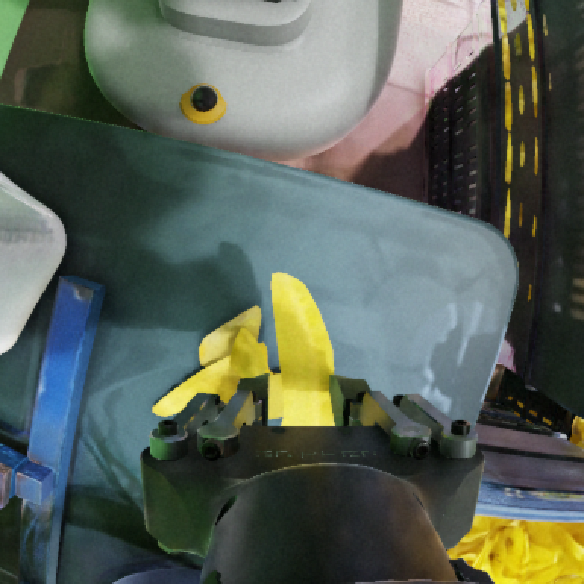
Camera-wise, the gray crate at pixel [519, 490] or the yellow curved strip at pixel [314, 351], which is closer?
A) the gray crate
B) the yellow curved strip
B

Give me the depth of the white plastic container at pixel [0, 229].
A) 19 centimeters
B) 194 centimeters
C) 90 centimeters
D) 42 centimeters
A

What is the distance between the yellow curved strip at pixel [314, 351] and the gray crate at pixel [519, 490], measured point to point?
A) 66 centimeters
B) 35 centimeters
B

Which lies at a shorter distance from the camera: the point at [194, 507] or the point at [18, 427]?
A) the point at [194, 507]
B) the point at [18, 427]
A

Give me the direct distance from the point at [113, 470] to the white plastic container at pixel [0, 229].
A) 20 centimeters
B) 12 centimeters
A

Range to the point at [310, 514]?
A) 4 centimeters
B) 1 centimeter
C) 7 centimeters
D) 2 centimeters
C

